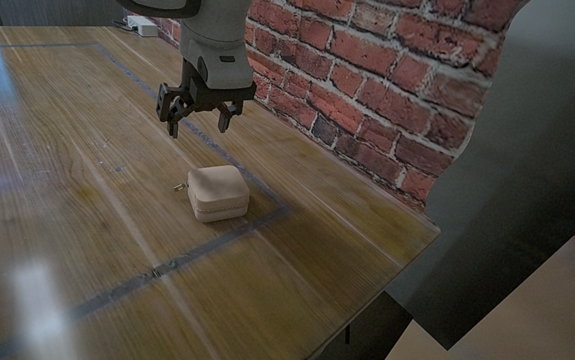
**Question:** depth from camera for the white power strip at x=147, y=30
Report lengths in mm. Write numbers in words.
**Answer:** one thousand two hundred ninety-five millimetres

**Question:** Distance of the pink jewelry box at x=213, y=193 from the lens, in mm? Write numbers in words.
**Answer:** five hundred forty millimetres

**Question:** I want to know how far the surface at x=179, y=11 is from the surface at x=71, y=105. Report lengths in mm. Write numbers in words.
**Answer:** five hundred eighty-seven millimetres

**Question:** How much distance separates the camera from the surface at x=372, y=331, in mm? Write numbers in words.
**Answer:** one thousand three hundred ninety-seven millimetres

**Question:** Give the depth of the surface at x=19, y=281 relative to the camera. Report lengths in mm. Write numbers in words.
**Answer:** four hundred five millimetres

